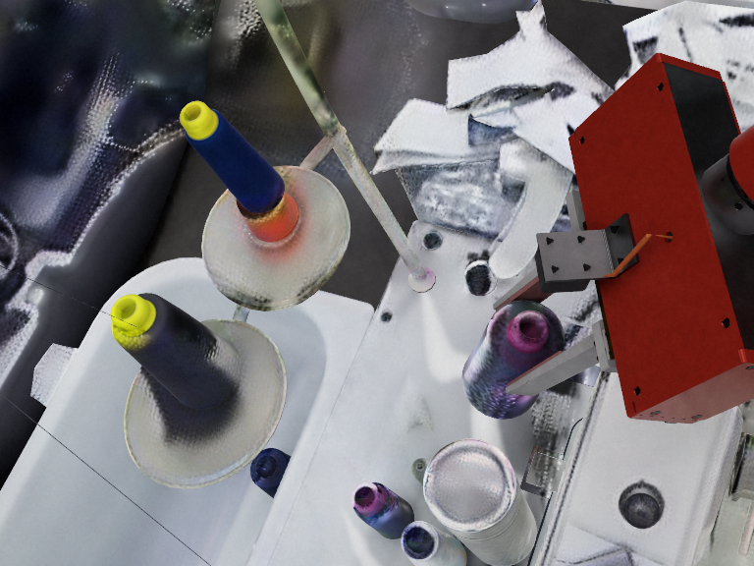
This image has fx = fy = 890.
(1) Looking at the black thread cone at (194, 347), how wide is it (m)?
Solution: roughly 0.045 metres
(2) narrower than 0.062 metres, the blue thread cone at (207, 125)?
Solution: yes
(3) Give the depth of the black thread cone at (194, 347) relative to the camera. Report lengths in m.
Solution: roughly 0.532 metres
